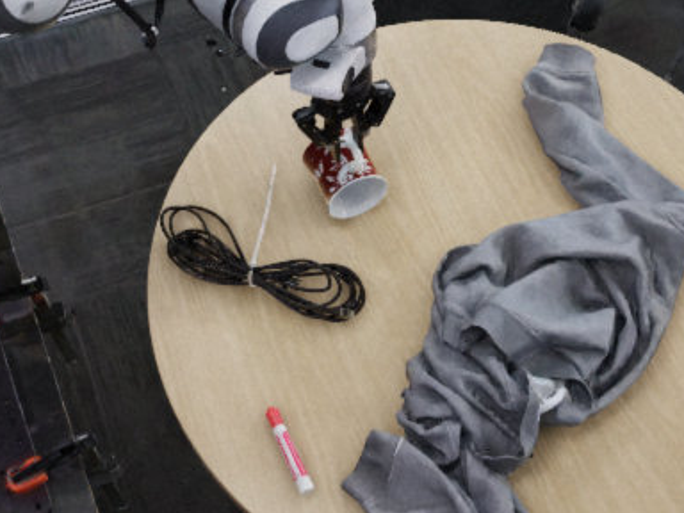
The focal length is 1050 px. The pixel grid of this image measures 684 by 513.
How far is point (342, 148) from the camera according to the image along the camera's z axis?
1453 millimetres

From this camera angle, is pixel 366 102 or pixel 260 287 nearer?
pixel 366 102

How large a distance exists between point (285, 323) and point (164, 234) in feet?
0.679

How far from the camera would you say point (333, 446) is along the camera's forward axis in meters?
1.336

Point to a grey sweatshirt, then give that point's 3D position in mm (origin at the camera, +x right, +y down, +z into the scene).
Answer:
(581, 333), at (303, 98, 1334)

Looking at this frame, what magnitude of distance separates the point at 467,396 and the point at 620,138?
0.524m

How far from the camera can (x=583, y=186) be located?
1.511m

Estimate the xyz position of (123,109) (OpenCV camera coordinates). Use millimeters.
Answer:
(-523, -352, 2500)

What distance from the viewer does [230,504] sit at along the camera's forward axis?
204.9cm

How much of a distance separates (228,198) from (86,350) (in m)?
0.829

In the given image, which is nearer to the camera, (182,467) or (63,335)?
(63,335)

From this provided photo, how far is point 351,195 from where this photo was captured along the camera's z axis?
4.960 feet

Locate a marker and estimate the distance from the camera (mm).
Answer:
(300, 471), 1299 mm

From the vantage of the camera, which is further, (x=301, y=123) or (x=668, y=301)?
(x=668, y=301)

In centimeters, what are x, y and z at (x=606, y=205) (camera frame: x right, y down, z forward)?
(36.0, -6.9, 144.2)

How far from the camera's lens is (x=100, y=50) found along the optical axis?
258.4cm

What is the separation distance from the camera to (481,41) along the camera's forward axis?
1.668 m

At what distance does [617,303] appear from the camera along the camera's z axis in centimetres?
138.5

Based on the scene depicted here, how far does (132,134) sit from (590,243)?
53.96 inches
